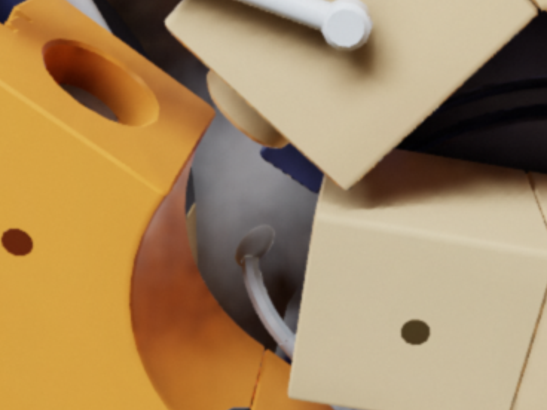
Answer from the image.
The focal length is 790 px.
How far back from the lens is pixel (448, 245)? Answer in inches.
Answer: Looking through the camera, pixel (448, 245) is about 4.3 in away.
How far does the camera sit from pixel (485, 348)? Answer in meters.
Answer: Measured from the camera, pixel (485, 348) is 0.116 m away.
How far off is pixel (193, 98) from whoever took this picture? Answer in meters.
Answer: Along the camera's viewing axis, pixel (193, 98) is 0.136 m out.
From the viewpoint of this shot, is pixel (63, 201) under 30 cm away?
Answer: yes
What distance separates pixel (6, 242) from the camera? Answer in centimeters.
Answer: From the lens, pixel (6, 242) is about 11.6 cm away.
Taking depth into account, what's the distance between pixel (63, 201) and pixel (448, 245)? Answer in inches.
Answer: In the real scene, pixel (63, 201) and pixel (448, 245) are separated by 2.1 in, point to point.
